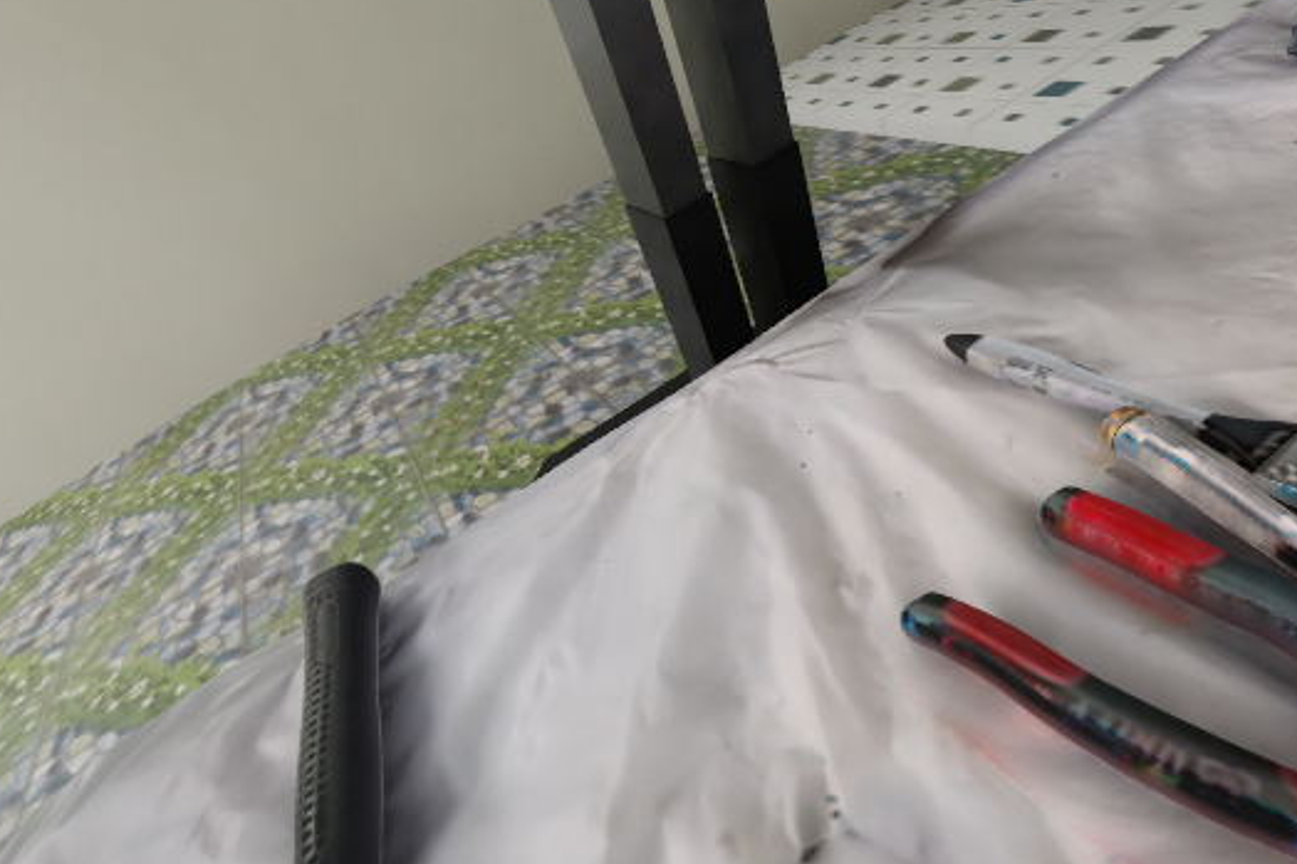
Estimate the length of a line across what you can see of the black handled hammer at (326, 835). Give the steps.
Real size ~ 2.3 cm
Opposite edges: (292, 835), (381, 837)
Size in pixels = sqrt((381 - 292)**2 + (837 - 835)**2) = 89 px
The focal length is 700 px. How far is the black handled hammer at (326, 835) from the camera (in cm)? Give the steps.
Depth = focal length * real size / size in pixels = 700 * 2.3 / 89 = 18.1 cm
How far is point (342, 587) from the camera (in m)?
0.254
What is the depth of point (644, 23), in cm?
51.6
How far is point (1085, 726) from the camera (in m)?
0.140
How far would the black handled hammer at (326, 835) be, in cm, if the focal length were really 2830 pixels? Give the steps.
Depth = focal length * real size / size in pixels = 2830 * 2.3 / 89 = 73.1 cm
